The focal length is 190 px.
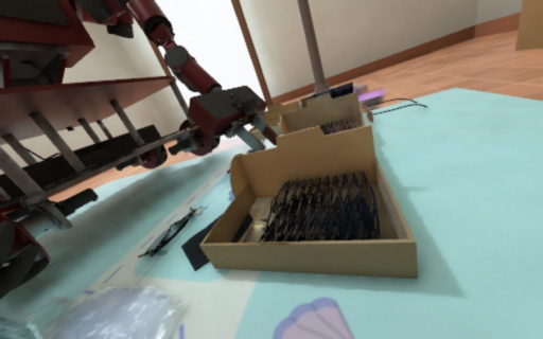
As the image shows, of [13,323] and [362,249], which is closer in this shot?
[362,249]

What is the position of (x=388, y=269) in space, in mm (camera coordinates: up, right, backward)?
(-91, 106, -168)

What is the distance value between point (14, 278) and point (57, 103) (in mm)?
387

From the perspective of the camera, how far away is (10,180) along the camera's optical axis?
1.534ft

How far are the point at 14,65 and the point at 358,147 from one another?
0.920m

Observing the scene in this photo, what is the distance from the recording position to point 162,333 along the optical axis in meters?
0.194

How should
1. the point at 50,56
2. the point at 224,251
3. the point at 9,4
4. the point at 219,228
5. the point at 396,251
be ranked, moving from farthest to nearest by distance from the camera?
the point at 50,56 > the point at 9,4 > the point at 219,228 > the point at 224,251 > the point at 396,251

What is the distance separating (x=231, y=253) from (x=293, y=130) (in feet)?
1.568

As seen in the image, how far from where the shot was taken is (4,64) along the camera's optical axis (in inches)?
18.28

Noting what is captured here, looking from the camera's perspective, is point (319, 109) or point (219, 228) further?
point (319, 109)

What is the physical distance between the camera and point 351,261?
17.6cm

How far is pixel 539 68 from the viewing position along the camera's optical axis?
0.519 meters

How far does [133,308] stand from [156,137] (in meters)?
0.773

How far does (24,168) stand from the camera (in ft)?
1.613

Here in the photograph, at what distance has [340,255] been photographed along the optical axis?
0.176 meters

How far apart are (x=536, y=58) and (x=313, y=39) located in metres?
0.837

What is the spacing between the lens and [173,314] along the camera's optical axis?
0.686ft

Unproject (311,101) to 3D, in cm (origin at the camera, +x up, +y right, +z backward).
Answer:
(20.8, 12.1, -56.5)

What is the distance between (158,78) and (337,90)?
695 millimetres

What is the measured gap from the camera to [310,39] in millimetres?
1026

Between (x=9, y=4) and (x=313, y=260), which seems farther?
(x=9, y=4)

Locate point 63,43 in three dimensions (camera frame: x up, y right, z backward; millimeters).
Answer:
(362, -600, -534)

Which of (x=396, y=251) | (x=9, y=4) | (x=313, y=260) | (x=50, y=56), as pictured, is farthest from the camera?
(x=50, y=56)
